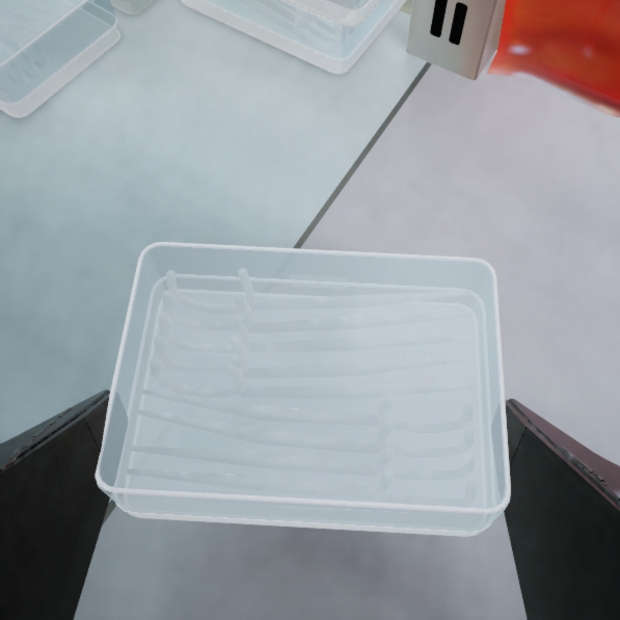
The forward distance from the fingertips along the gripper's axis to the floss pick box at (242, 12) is 18.0 centimeters.
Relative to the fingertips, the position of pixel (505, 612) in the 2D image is lower.
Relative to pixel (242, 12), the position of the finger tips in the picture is lower.
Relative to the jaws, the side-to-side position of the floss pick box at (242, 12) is 3.4 centimeters to the left.
